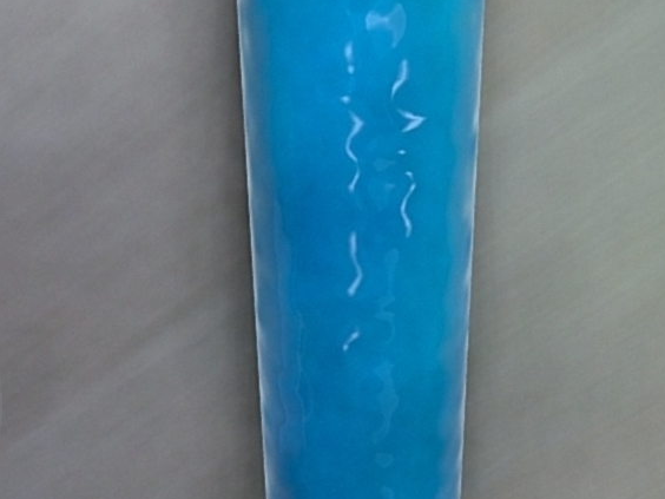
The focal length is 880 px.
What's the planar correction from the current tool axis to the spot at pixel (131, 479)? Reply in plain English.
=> In the end effector's frame, pointing the fingers straight at the spot at pixel (131, 479) calls for a shift of 6.1 cm to the left and 11.9 cm down.
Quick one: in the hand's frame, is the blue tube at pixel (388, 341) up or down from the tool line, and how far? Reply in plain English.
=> Shift 5.0 cm down.
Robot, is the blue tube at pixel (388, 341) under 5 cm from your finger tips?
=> no
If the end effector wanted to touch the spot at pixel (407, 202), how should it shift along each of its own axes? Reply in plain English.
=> Move the gripper 0.6 cm to the right, 2.2 cm down and 8.1 cm forward.
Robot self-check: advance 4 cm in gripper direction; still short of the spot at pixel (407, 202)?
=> yes
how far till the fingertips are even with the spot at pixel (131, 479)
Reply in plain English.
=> The spot at pixel (131, 479): 12.5 cm.
